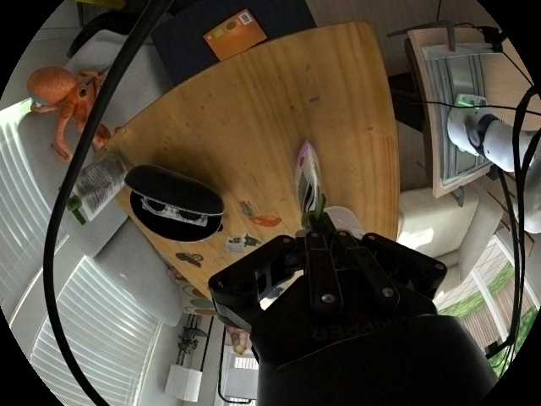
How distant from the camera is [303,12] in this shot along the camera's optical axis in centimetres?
47.7

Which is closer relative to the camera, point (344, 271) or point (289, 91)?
point (344, 271)

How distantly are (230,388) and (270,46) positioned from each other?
179.6 cm

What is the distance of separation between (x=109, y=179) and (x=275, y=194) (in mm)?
269

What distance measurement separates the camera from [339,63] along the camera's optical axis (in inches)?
7.44

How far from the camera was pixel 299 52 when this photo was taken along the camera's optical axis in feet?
0.607

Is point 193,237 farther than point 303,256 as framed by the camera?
Yes

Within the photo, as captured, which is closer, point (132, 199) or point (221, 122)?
point (221, 122)

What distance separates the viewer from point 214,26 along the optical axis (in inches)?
20.35

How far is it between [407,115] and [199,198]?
79.8 centimetres

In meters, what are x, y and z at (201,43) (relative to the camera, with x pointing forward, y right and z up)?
(0.556, -0.262, 0.606)

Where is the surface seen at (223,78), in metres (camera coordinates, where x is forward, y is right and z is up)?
(0.207, -0.057, 0.153)

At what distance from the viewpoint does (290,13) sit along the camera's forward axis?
48.5 centimetres

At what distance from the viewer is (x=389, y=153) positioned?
9.83 inches

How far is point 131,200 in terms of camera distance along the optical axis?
0.898ft

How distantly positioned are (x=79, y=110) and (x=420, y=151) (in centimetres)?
200.6

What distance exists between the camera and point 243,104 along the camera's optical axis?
22.6 centimetres

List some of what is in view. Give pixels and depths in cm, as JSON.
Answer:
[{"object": "arc lamp", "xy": [243, 380], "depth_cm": 104.9}, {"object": "shelf lamp", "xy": [186, 381], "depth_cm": 108.5}, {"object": "book", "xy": [221, 38], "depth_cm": 54.3}, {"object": "black oval case", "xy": [149, 175], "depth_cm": 22.2}, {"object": "pouch", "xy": [112, 167], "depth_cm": 24.6}]
